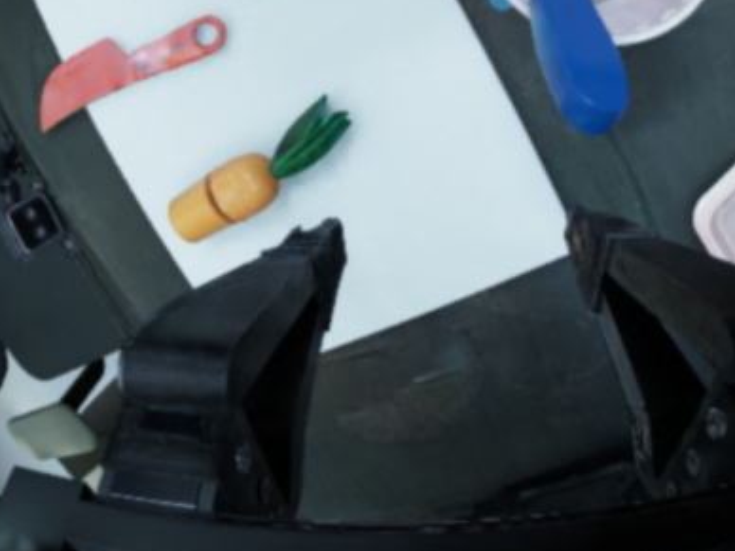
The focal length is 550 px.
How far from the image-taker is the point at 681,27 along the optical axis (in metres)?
0.25

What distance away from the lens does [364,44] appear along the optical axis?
0.30m

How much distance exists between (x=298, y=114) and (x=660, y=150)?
8.89 inches

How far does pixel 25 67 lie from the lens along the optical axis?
0.38 meters

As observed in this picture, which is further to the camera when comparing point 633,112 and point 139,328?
point 633,112

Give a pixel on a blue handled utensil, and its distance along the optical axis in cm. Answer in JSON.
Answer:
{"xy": [591, 88], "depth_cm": 15.2}

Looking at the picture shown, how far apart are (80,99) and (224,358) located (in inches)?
14.80

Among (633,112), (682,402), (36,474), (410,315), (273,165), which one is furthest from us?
(410,315)

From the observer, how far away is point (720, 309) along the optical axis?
7.5 cm

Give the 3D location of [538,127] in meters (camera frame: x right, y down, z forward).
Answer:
(0.101, -0.086, 0.305)

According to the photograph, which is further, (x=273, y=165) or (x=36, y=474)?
(x=273, y=165)

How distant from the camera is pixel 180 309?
94mm

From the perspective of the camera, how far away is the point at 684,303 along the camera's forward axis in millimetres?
84

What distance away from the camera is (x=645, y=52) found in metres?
0.27

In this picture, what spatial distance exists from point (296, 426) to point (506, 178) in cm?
24.5

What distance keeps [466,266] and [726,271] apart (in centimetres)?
26.5

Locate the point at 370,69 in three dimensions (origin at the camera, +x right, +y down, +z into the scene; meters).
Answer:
(0.000, -0.122, 0.310)

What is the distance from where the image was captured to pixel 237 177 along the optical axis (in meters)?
0.32
